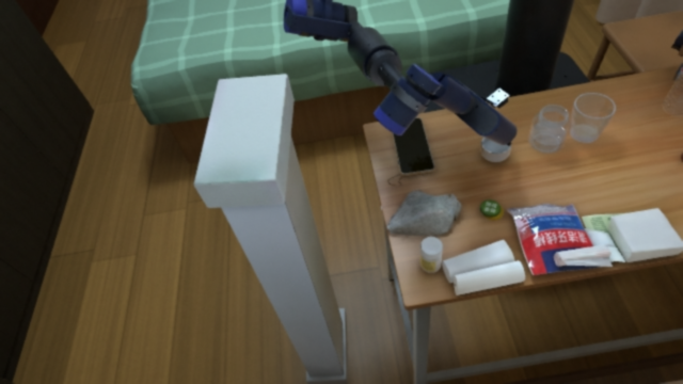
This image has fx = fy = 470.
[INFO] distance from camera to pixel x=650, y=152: 0.99 m
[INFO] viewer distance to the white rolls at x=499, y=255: 0.86 m
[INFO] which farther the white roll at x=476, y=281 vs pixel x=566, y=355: Pixel x=566, y=355
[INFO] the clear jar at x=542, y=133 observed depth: 0.98 m
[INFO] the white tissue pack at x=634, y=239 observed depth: 0.84 m
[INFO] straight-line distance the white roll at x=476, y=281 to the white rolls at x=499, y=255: 0.07 m
